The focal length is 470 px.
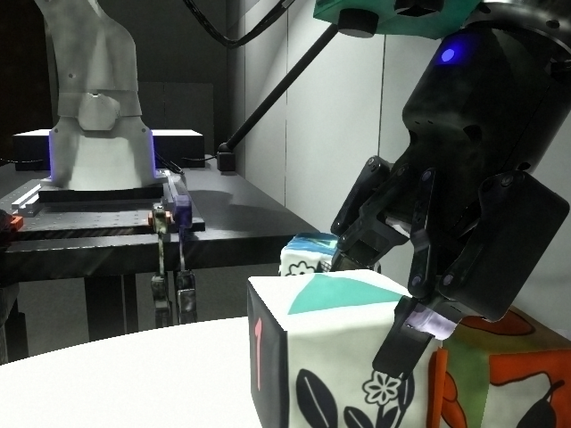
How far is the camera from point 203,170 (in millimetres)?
1242

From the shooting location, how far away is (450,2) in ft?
0.70

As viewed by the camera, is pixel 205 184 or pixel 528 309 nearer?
pixel 205 184

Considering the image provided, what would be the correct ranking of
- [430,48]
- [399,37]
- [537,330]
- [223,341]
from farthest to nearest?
[399,37], [430,48], [223,341], [537,330]

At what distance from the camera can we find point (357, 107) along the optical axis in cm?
198.0

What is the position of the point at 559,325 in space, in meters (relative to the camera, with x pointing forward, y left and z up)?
(1.064, -0.618, -0.251)

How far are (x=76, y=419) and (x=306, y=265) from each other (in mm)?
208

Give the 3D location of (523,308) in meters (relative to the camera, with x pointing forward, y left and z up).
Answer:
(1.164, -0.587, -0.235)

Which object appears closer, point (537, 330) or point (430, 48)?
point (537, 330)

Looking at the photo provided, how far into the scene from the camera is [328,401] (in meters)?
0.21

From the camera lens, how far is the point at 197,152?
1.29 meters

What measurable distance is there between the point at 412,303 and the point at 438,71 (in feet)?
0.38

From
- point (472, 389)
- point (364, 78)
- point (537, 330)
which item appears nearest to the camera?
point (472, 389)

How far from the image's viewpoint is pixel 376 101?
1.82m

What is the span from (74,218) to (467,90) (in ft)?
1.81

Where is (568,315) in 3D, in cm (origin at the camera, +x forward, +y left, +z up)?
(104.0, -62.4, -22.3)

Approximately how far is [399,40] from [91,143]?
1303 millimetres

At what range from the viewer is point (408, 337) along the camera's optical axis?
0.21m

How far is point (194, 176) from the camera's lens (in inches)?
44.24

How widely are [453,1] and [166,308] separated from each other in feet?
1.47

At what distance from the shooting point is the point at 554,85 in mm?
217

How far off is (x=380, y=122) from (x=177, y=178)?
1.03 meters

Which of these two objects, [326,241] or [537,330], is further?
[326,241]
